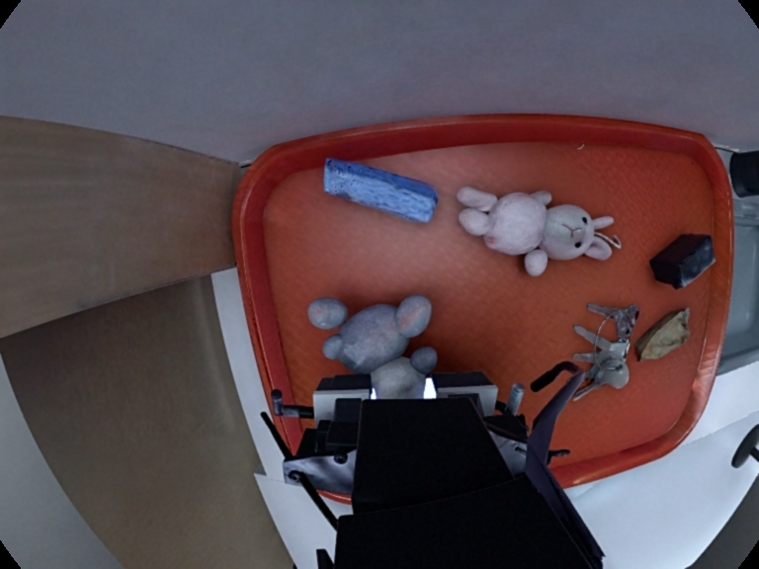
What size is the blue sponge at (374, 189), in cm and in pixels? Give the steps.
Physical span ≈ 6.5 cm
Opposite edges: (324, 176), (435, 206)
Span in pixels = √((435 - 324)² + (206 - 176)²) = 115 px
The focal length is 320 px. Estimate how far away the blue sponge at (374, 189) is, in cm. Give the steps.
Depth = focal length · physical span / span in pixels = 320 · 6.5 / 115 = 18.1 cm
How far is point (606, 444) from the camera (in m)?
0.208
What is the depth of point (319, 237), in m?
0.208
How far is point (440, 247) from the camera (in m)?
0.198
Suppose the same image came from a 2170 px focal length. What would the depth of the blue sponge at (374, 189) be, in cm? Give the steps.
Depth = focal length · physical span / span in pixels = 2170 · 6.5 / 115 = 122.7 cm
